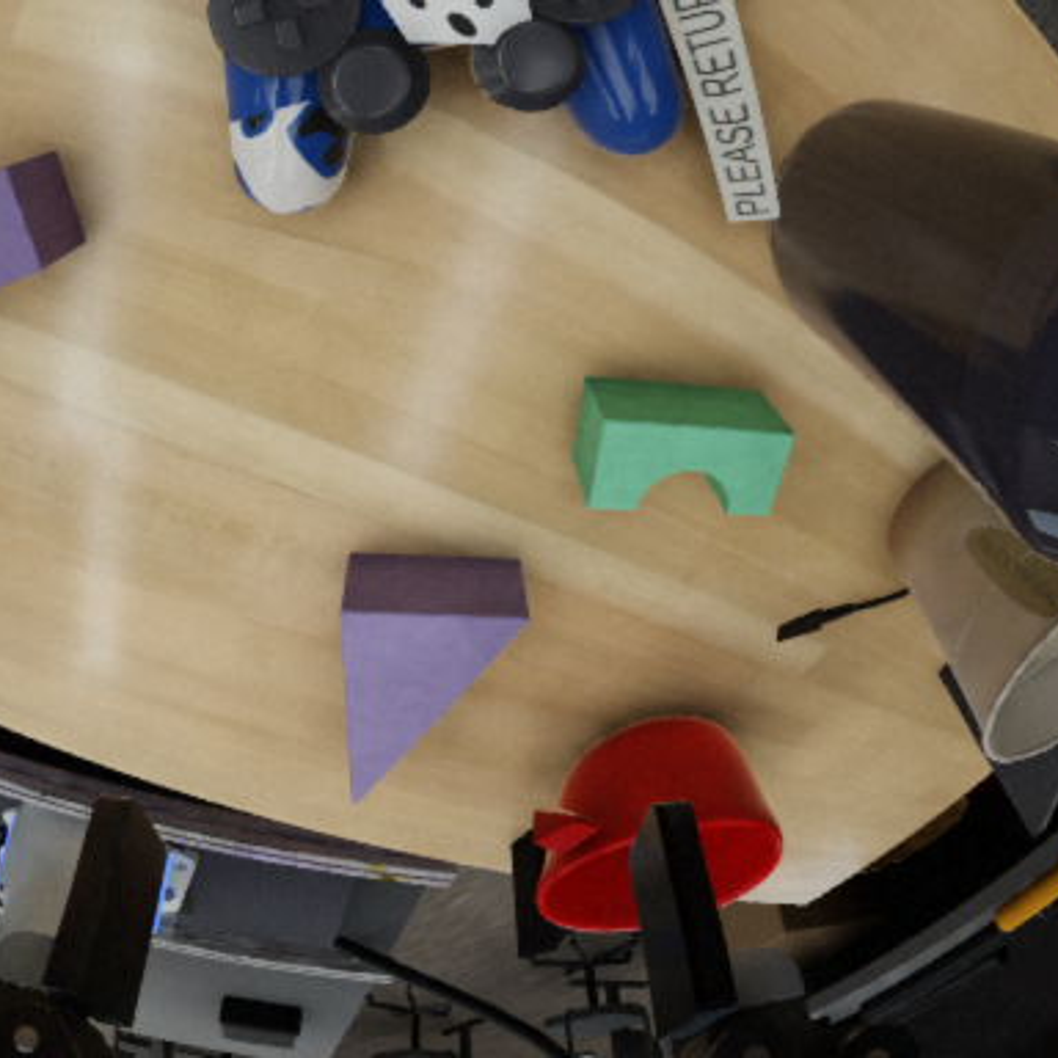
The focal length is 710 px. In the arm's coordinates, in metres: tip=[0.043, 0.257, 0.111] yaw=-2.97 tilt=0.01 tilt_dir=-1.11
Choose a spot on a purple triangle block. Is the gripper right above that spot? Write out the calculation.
Purple triangle block: at (439, 604)
Where the gripper would land: (413, 374)
Offset right in the picture ≈ 0.010 m
Offset up in the picture ≈ -0.085 m
Picture right, in the arm's axes = (cos(yaw), sin(yaw)) = (cos(-2.97), sin(-2.97)) = (-0.985, -0.171)
Picture up, in the arm's axes = (-sin(yaw), cos(yaw)) = (0.171, -0.985)
Move = offset right × picture right + offset up × picture up = 0.010 × (-0.985, -0.171) + (-0.085) × (0.171, -0.985) = (-0.024, 0.082) m
Target = tip + move = (0.043, 0.257) + (-0.024, 0.082) = (0.019, 0.339) m
Distance to move = √((-0.024)² + 0.082²) = 0.085 m
Lined up (within 0.02 m)? 0.085 ≥ 0.02, so no
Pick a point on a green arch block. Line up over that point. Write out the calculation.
Green arch block: at (734, 453)
Where the gripper would land: (413, 374)
Offset right in the picture ≈ 0.114 m
Offset up in the picture ≈ -0.011 m
Picture right, in the arm's axes = (cos(yaw), sin(yaw)) = (cos(-2.97), sin(-2.97)) = (-0.985, -0.171)
Picture up, in the arm's axes = (-sin(yaw), cos(yaw)) = (0.171, -0.985)
Move = offset right × picture right + offset up × picture up = 0.114 × (-0.985, -0.171) + (-0.011) × (0.171, -0.985) = (-0.114, -0.009) m
Target = tip + move = (0.043, 0.257) + (-0.114, -0.009) = (-0.071, 0.248) m
Distance to move = √((-0.114)² + (-0.009)²) = 0.114 m
Lined up already (within 0.02 m)? 0.114 ≥ 0.02, so no
